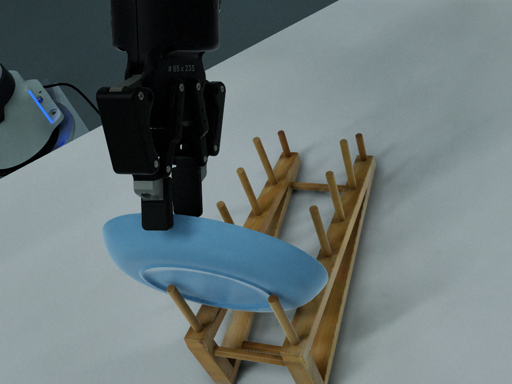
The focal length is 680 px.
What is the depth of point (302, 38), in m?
1.037
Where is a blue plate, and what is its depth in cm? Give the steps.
Position in the image: (214, 257)
Opposite edges: (102, 237), (322, 288)
Size in the image = √((322 − 102)² + (288 − 237)²) = 226 px
True size ≈ 18.4 cm
Depth = focal length × true size / size in the image = 680 × 18.4 / 226 = 55.4 cm
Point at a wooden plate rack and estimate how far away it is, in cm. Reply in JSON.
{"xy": [315, 318], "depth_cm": 63.1}
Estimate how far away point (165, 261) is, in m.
0.527
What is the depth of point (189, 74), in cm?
49.3
